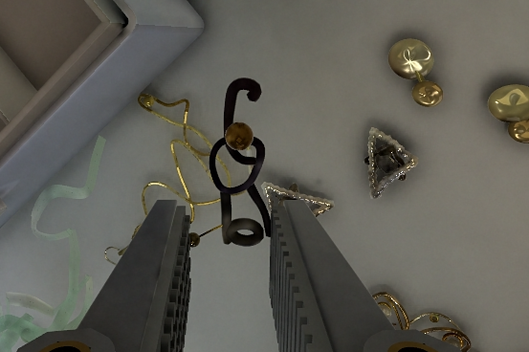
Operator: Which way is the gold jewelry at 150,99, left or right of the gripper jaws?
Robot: Left, judging by the image.
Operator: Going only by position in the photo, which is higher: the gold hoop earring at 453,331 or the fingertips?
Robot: In the photo, the fingertips appear higher than the gold hoop earring at 453,331.
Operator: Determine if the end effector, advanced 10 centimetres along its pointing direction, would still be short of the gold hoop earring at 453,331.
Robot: nope
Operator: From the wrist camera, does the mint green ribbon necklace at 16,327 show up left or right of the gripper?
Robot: My answer: left.
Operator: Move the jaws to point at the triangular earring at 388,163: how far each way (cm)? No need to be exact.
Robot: 6 centimetres to the right and 0 centimetres up, roughly.
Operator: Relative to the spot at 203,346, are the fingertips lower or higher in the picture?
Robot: In the picture, the fingertips appear higher than the spot at 203,346.
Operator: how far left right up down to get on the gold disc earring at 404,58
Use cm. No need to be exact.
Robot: Correction is 6 centimetres to the right and 4 centimetres up.
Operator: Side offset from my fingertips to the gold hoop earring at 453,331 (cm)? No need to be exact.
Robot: Estimate: 8 centimetres to the right.
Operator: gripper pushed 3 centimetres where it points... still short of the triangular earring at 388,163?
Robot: yep
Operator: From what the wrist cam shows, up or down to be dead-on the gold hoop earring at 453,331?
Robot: Move down in the image.
